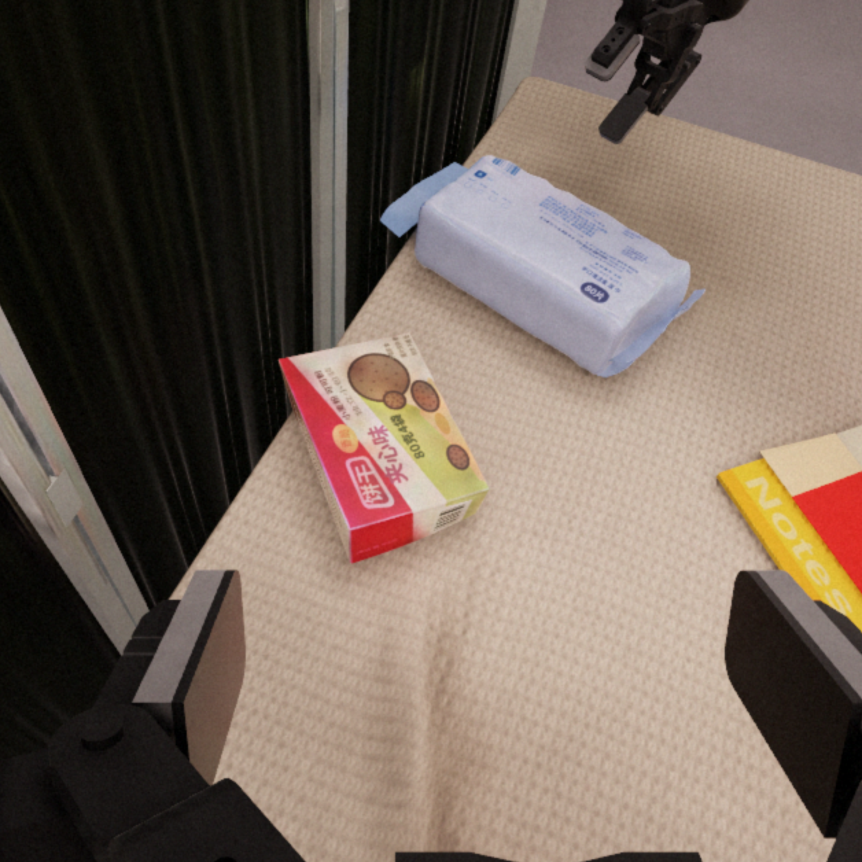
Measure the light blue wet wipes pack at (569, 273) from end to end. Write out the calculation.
Real size ≈ 25.3 cm
Endpoints: (422, 179), (662, 332)
Apparent size = √((662 - 422)² + (332 - 179)²) = 285 px
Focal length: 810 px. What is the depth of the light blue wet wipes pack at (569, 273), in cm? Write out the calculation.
Distance = focal length · real size / apparent size = 810 · 25.3 / 285 = 71.9 cm
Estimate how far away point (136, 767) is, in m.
0.091
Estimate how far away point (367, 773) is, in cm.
47.8
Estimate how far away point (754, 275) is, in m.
0.749
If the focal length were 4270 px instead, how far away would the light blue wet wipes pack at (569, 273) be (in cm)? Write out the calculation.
Distance = focal length · real size / apparent size = 4270 · 25.3 / 285 = 379.1 cm
